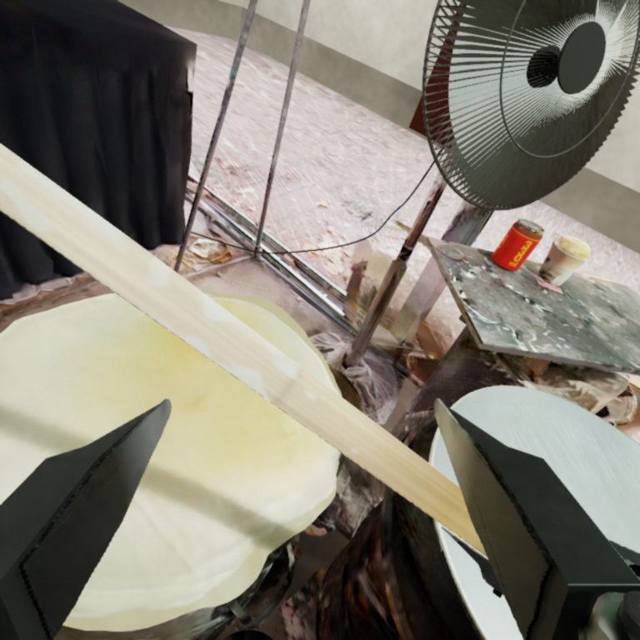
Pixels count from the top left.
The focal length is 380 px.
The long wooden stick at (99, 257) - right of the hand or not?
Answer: no
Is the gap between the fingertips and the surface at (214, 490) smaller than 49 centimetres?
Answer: yes
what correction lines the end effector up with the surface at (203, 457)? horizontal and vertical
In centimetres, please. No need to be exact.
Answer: Jog 11 centimetres to the left and 19 centimetres down.
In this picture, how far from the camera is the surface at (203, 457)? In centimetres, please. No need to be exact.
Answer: 37 centimetres or so.
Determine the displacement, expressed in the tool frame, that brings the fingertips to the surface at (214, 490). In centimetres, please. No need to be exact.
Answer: In the end effector's own frame, reaching the surface at (214, 490) takes a move of 9 centimetres to the left, 21 centimetres down and 17 centimetres forward.
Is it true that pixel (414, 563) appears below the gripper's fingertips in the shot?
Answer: Yes.
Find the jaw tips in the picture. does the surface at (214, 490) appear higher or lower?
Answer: The surface at (214, 490) is lower in the picture.
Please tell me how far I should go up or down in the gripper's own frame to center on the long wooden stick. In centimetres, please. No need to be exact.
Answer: 3 centimetres up.
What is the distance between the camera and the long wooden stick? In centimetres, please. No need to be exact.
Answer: It's 18 centimetres away.
